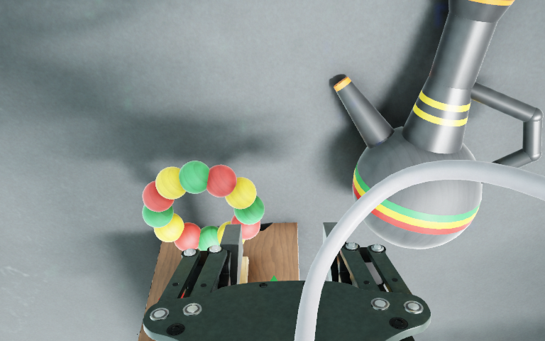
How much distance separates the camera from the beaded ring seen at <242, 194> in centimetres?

About 22.1 centimetres.

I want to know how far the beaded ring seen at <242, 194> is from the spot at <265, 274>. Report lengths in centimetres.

About 9.5 centimetres.

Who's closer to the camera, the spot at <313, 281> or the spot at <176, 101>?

The spot at <313, 281>.

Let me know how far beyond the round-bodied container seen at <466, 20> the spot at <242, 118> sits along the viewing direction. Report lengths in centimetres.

About 6.9 centimetres.

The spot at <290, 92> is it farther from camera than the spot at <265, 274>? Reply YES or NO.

NO.

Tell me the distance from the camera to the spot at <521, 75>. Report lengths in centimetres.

About 24.2 centimetres.

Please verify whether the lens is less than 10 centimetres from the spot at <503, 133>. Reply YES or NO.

NO.

